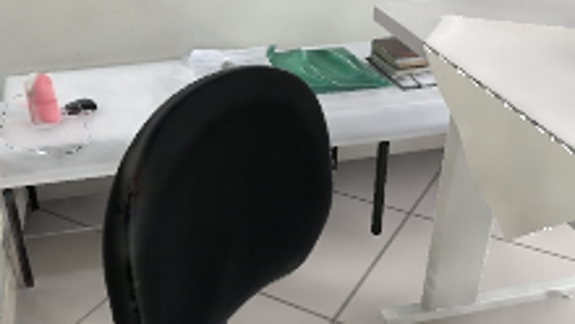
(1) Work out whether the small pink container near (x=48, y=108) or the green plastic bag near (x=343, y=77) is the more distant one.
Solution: The green plastic bag
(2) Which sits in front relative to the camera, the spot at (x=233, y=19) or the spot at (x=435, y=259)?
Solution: The spot at (x=435, y=259)
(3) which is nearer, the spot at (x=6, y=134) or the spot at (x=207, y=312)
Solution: The spot at (x=207, y=312)
